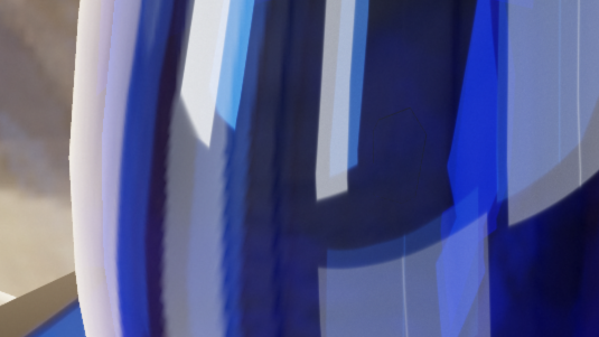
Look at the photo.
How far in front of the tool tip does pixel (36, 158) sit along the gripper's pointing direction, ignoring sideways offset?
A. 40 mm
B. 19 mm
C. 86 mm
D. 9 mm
B.
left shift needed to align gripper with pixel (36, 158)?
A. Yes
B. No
A.
